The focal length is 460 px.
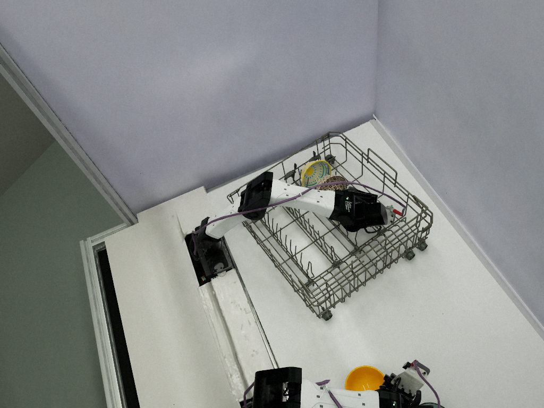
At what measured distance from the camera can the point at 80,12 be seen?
1138 millimetres

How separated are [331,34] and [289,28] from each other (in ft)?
0.504

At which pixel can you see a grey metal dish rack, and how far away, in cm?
(331, 160), 170.8 cm

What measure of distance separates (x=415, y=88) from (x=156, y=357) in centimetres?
115.8

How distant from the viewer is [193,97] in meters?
1.453

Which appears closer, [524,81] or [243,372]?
[524,81]

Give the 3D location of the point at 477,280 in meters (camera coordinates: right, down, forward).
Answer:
(0.626, 0.234, 1.409)

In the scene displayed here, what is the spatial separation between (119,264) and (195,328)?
1.276 ft

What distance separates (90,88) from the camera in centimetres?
130.0

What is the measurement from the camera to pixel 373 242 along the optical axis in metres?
1.535

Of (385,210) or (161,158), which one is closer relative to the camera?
(385,210)

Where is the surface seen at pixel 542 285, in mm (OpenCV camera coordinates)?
(715, 214, 1224)

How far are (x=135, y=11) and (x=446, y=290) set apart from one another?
1.183 meters

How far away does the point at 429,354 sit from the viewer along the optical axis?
131.5 cm

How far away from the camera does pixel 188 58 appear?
134.4 cm

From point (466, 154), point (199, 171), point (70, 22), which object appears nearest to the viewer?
point (70, 22)

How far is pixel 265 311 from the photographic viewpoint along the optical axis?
1464mm

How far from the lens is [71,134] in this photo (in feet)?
4.472
